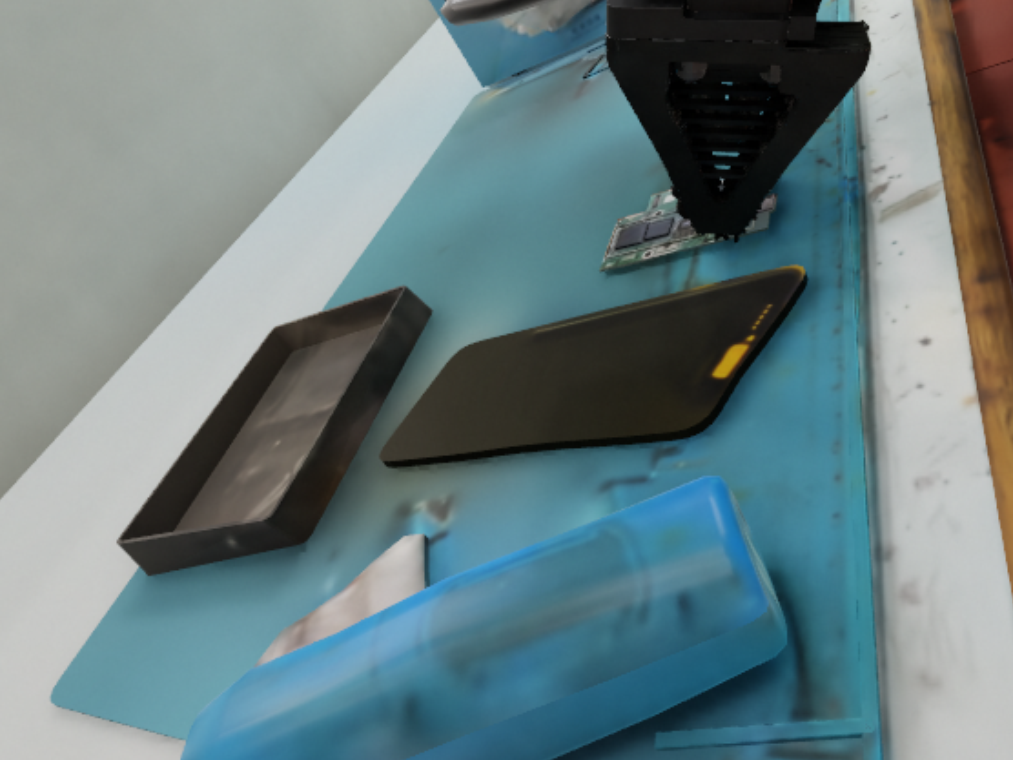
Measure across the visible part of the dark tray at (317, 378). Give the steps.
Physical size ≈ 13.5 cm
Edge pixels: (192, 566), (398, 286)
Size in the image = √((398 - 192)² + (566 - 286)²) = 348 px
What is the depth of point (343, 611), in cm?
22.9
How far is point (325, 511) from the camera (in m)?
0.283
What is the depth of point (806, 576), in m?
0.176
